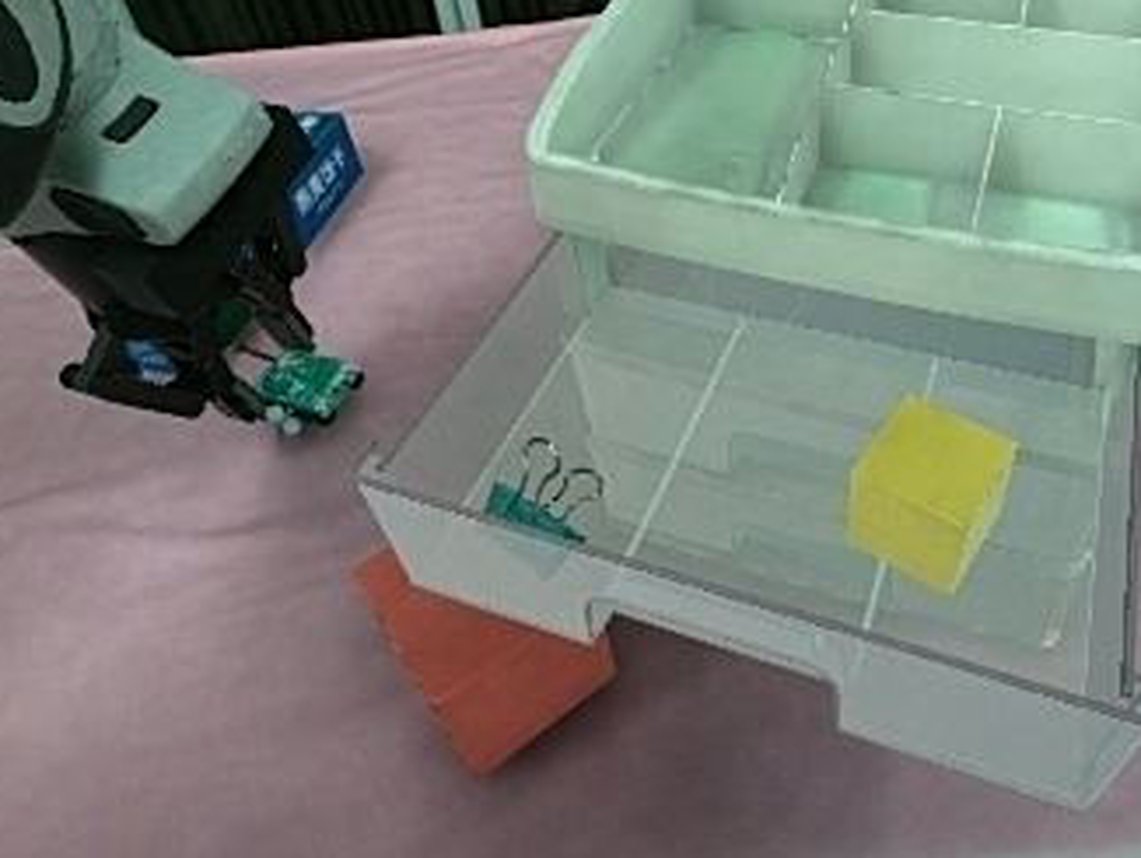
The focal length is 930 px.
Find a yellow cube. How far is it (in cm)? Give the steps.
Location: (911, 488)
Edges: (887, 560), (965, 420)
Size in the image = √((965 − 887)² + (560 − 420)²) = 160 px
Actual size ≈ 4.8 cm
Distance = focal length × actual size ÷ size in the image = 930 × 4.8 ÷ 160 = 27.9 cm
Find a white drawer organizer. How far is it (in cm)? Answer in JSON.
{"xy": [1051, 92], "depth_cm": 33.6}
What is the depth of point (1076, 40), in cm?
32.0
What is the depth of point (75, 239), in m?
0.359
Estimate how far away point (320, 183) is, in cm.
64.2
